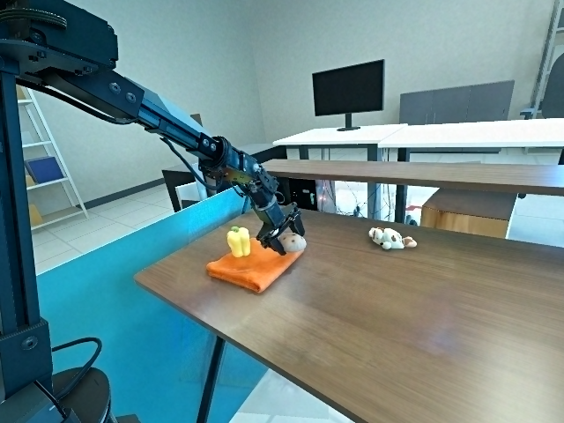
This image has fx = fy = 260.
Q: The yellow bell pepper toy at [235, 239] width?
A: 4.3 cm, roughly.
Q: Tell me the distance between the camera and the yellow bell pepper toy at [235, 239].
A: Around 52.2 cm.
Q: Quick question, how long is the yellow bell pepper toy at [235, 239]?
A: It measures roughly 6.2 cm.
